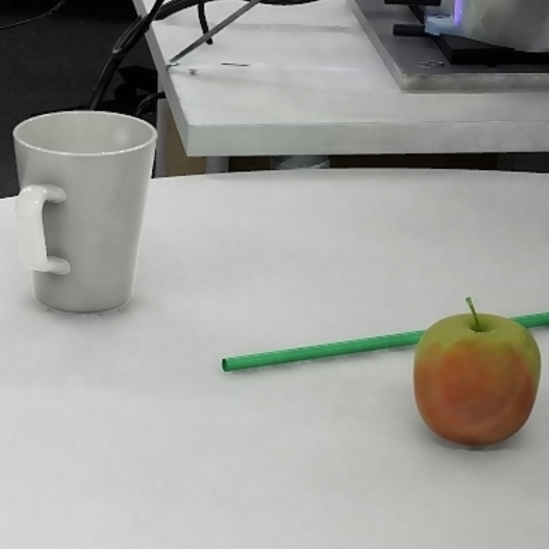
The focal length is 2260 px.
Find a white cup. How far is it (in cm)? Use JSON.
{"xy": [64, 197], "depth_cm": 136.1}
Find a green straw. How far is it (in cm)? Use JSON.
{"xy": [352, 345], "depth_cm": 134.0}
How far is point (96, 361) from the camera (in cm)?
133.7
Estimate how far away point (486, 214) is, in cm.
157.1
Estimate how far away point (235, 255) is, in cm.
149.9
